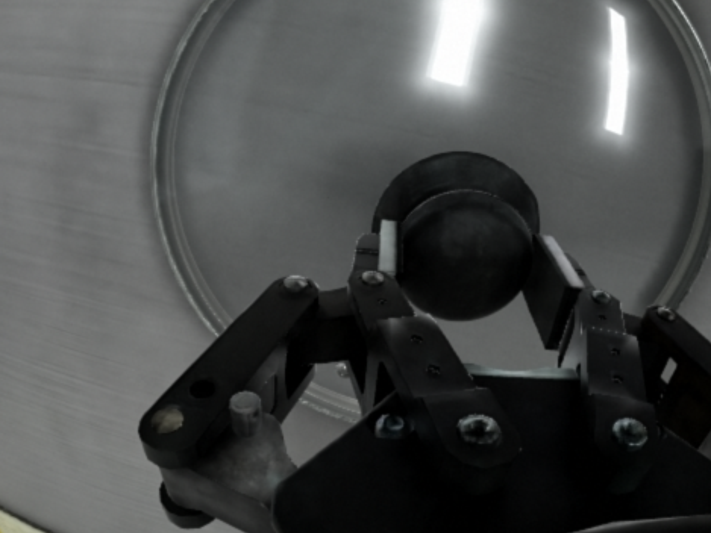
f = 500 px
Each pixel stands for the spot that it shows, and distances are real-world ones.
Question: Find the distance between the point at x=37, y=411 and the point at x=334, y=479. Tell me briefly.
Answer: It's about 32.0 centimeters.

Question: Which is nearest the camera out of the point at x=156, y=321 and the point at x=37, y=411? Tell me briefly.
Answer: The point at x=156, y=321, I think.

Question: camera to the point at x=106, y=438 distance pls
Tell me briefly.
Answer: Roughly 29.8 centimeters from the viewpoint.

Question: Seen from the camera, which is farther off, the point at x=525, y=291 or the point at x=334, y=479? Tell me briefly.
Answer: The point at x=525, y=291, I'd say.

